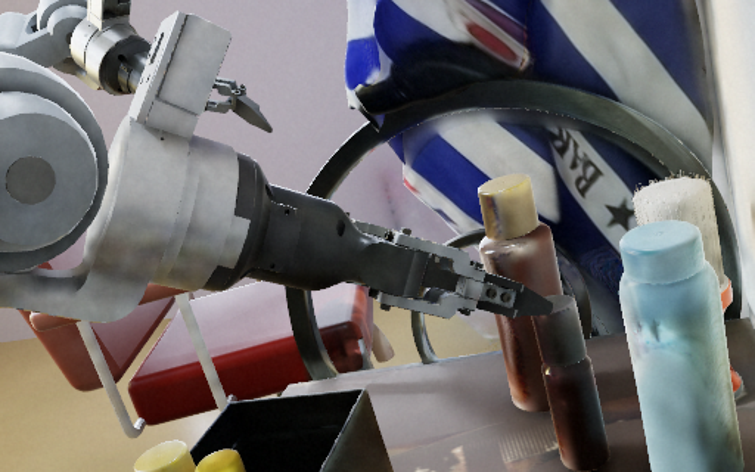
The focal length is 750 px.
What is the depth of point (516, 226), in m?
0.536
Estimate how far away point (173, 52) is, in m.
0.337
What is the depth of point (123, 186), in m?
0.314
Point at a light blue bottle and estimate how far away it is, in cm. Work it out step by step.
Position in the image: (659, 337)
Endpoints: (635, 378), (729, 364)
Apparent size = sqrt((729 - 635)^2 + (378 - 364)^2) = 95 px
Real size ≈ 5.1 cm
Distance from the camera = focal length * real size / apparent size = 750 * 5.1 / 95 = 40.3 cm
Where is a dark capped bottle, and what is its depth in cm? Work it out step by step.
Position in the image: (569, 387)
Endpoints: (553, 420), (601, 409)
Apparent size = sqrt((601 - 553)^2 + (420 - 409)^2) = 49 px
Real size ≈ 3.1 cm
Distance from the camera = focal length * real size / apparent size = 750 * 3.1 / 49 = 47.4 cm
